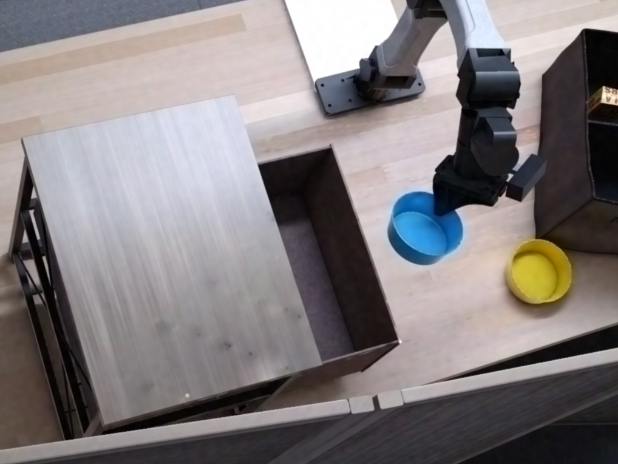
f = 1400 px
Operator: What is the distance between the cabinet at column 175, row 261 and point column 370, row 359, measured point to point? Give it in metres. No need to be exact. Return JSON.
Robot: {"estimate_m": 0.5}
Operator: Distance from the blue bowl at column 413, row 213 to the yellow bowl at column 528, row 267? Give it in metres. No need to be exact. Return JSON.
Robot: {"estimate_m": 0.4}
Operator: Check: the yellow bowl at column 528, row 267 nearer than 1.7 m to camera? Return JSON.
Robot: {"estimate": false}
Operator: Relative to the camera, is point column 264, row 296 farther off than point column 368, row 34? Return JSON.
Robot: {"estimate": false}
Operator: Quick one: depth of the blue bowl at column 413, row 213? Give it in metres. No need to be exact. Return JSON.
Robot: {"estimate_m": 2.2}
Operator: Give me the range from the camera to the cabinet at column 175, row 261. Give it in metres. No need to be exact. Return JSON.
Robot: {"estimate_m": 1.9}
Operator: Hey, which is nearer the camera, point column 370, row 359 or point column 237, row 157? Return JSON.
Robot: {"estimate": "point column 237, row 157"}
